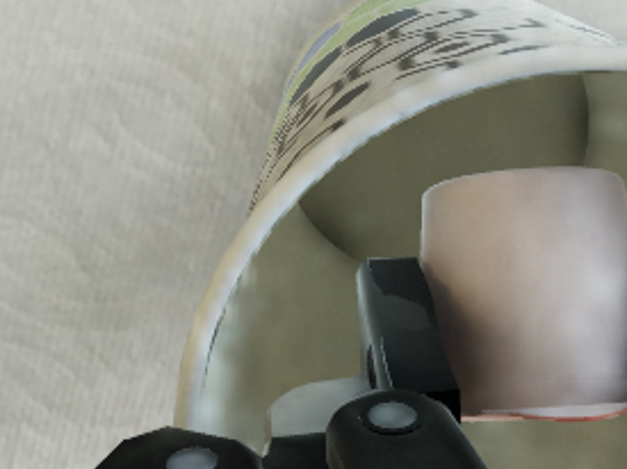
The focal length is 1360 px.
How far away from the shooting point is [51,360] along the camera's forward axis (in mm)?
271

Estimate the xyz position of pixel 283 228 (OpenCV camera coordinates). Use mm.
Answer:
(-5, -1, 239)

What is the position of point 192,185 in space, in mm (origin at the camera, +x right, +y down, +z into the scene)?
(-23, -9, 261)

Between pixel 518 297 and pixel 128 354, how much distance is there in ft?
0.437

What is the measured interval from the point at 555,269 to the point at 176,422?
0.045m

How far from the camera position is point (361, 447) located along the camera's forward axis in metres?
0.119

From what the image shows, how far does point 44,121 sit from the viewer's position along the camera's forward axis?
25.5 centimetres

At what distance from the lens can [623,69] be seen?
138 mm

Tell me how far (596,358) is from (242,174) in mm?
120

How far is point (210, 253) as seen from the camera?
0.266 m

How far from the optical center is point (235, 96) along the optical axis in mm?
255

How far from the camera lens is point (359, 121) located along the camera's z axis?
0.139 meters

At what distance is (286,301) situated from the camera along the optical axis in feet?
0.729
